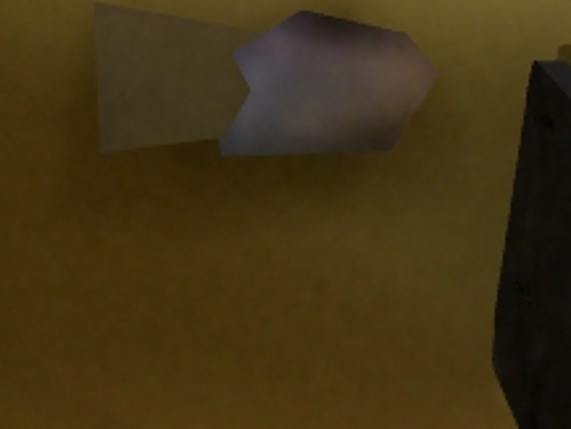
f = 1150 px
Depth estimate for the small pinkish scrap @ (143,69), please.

It's roughly 12 centimetres from the lens.

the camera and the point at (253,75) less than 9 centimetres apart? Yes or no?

no

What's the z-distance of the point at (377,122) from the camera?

The camera is 12 centimetres from the point at (377,122).

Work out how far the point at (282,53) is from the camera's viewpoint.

The point at (282,53) sits about 12 centimetres away.

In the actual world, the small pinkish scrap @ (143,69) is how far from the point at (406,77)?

It's about 3 centimetres.

